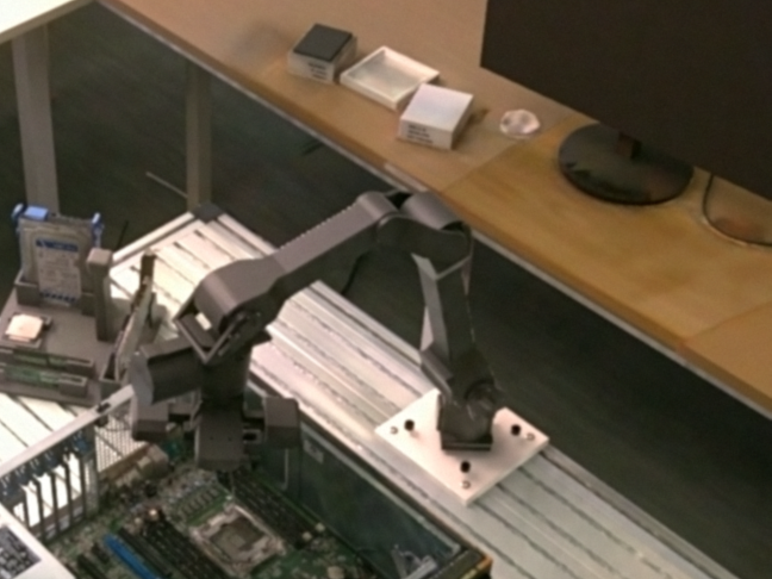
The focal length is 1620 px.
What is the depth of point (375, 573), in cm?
186.6
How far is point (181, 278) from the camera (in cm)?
231.0
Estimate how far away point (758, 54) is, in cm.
225.6
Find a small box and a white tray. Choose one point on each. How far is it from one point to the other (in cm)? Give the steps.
Small box: at (319, 57), depth ≈ 275.4 cm
White tray: at (384, 79), depth ≈ 276.7 cm
Gap in the image plane ≈ 11.6 cm
Depth gap = 276.7 − 275.4 = 1.3 cm
Distance = √(gap in the image plane² + depth gap²) = √(11.6² + 1.3²) = 11.7 cm
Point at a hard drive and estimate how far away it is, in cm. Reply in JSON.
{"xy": [53, 246], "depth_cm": 216.5}
